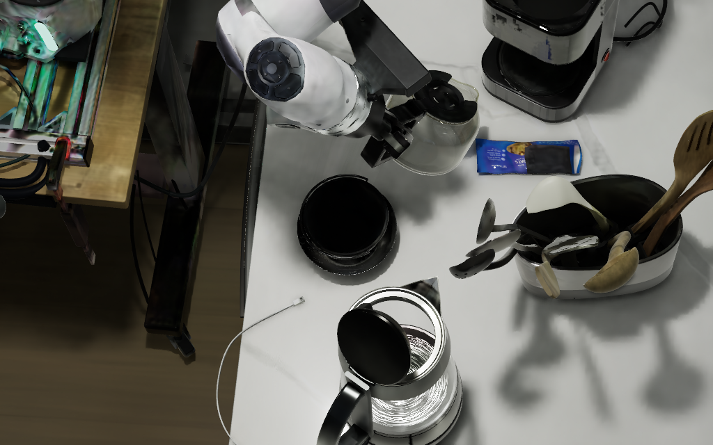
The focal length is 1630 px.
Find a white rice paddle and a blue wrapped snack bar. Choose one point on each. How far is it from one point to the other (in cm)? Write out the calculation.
White rice paddle: pixel (549, 195), depth ≈ 195.6 cm
Blue wrapped snack bar: pixel (519, 157), depth ≈ 218.4 cm
Offset across the image ≈ 5.6 cm
Depth offset = 218.4 - 195.6 = 22.8 cm
Distance = √(offset across the image² + depth offset²) = √(5.6² + 22.8²) = 23.5 cm
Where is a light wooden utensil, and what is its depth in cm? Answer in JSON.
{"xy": [694, 160], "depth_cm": 193.9}
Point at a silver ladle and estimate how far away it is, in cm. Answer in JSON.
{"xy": [483, 224], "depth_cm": 189.4}
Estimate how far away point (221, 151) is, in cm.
294.0
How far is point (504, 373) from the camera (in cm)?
208.1
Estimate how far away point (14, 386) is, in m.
3.084
